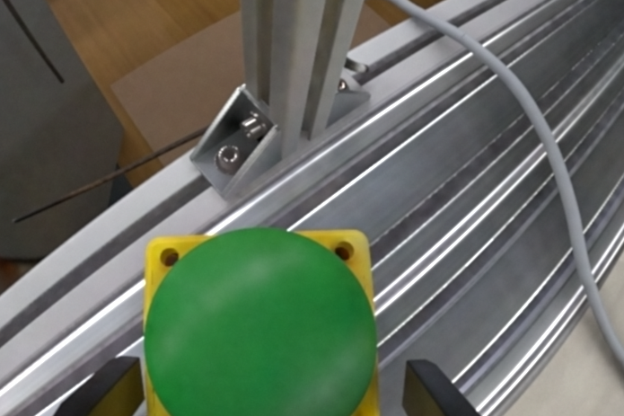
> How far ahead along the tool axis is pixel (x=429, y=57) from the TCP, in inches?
4.7
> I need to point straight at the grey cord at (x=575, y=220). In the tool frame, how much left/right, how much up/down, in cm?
15.8 right, 4.8 up
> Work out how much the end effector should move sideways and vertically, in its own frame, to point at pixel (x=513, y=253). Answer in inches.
5.1 right, 1.1 up
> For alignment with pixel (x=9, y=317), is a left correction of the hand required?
yep
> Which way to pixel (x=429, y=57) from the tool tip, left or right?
right
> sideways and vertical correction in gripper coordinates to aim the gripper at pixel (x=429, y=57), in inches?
3.8 right, 5.7 up
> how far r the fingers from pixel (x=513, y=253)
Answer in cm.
15.3
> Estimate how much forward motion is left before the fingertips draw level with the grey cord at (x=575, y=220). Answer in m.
0.059
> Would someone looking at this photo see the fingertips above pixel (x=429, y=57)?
nope
